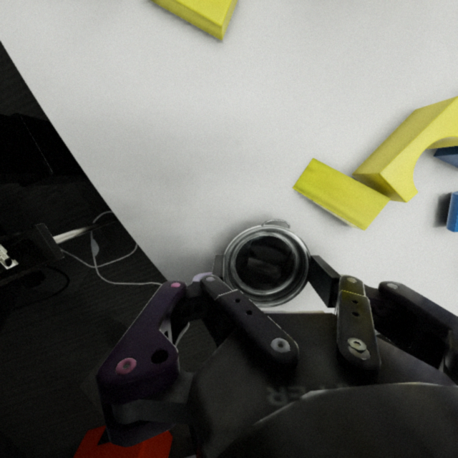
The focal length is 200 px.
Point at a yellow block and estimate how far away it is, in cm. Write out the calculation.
Pixel: (323, 191)
Endpoints: (304, 170), (376, 216)
Size in the image = √((376 − 304)² + (216 − 170)²) = 85 px
Physical size ≈ 6.1 cm
Depth = focal length × physical size ÷ size in the image = 200 × 6.1 ÷ 85 = 14.4 cm
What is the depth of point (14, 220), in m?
0.934
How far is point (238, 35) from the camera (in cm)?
13.9
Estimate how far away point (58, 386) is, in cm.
119.7
